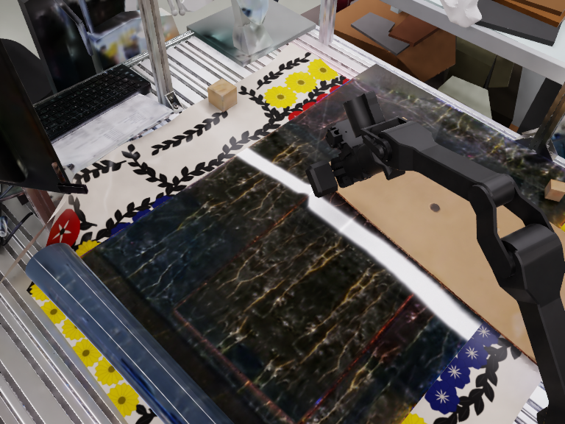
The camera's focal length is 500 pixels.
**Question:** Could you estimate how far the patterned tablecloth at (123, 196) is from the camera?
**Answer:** 1.029 m, roughly.

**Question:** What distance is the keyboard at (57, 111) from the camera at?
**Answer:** Somewhere near 1.169 m.

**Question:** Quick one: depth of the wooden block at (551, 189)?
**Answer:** I'd say 1.056 m.

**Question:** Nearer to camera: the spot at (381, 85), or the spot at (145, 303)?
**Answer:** The spot at (145, 303) is nearer.

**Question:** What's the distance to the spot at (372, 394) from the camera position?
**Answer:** It's roughly 0.801 m from the lens.

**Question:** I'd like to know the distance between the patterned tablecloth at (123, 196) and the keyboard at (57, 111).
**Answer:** Looks like 0.315 m.

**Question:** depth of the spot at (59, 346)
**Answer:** About 0.844 m.

